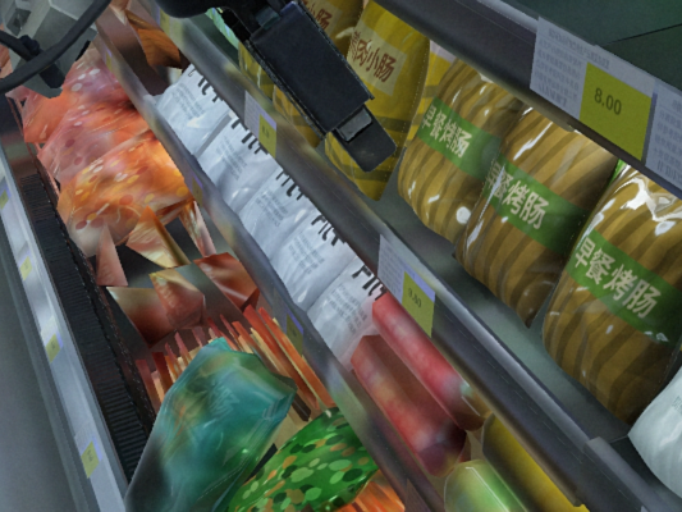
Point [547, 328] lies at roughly 723 mm from the camera.
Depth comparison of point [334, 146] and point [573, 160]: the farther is point [334, 146].
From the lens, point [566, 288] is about 706 mm away.
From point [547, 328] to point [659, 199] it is 106 mm.
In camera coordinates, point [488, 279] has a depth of 786 mm.
